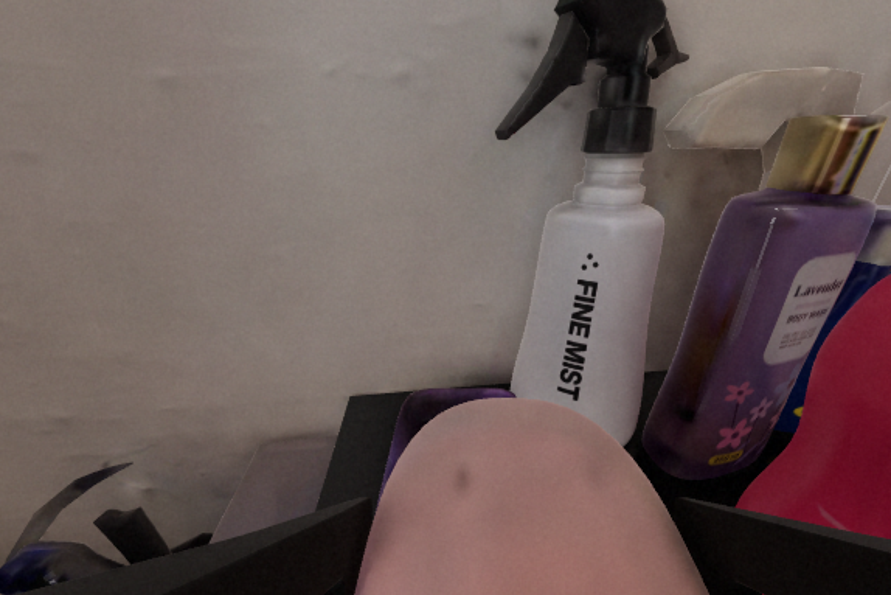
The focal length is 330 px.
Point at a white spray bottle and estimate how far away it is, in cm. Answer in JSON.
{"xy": [606, 222], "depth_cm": 15.3}
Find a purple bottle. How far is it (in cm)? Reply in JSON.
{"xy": [761, 295], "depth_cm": 13.9}
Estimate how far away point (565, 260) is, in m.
0.17
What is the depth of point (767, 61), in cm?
19.3
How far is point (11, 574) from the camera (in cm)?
15.1
